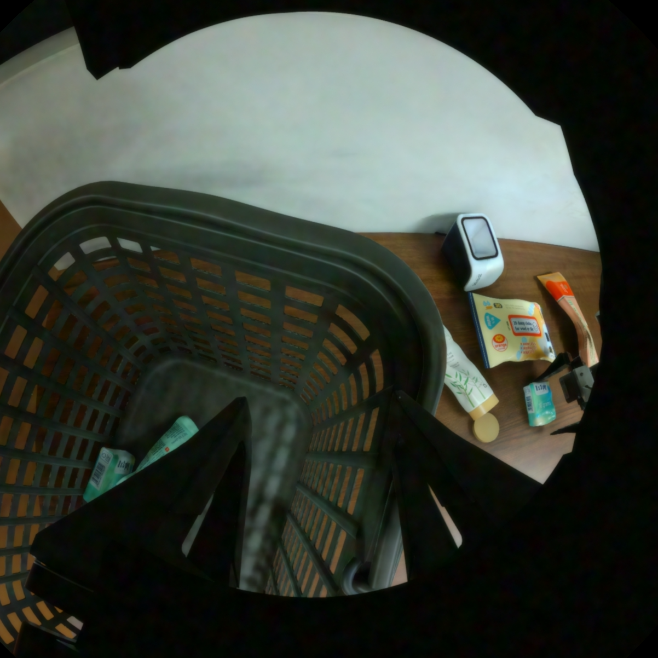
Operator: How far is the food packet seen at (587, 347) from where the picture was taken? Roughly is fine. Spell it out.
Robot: Forty-seven centimetres
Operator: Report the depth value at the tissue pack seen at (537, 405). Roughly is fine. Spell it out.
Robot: Forty-two centimetres
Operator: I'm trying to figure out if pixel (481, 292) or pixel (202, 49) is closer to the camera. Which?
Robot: Pixel (202, 49)
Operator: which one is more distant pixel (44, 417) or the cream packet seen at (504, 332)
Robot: The cream packet seen at (504, 332)
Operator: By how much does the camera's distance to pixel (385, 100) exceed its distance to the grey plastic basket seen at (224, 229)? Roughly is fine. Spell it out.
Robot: Thirteen centimetres
